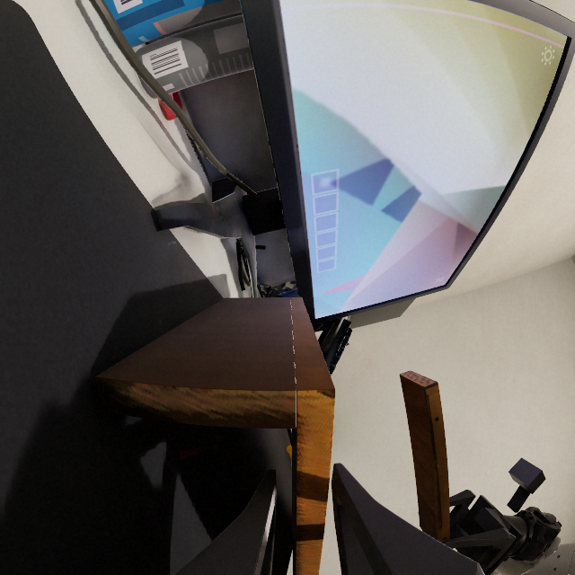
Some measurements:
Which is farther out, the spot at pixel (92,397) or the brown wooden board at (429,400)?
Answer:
the brown wooden board at (429,400)
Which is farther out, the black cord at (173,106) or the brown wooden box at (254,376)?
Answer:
the black cord
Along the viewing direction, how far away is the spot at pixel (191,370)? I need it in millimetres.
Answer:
approximately 90 mm
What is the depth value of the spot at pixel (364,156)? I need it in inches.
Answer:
approximately 9.2 in
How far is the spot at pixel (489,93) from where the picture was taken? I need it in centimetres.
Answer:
approximately 17.6 cm
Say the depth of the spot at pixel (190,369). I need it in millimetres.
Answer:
approximately 90 mm
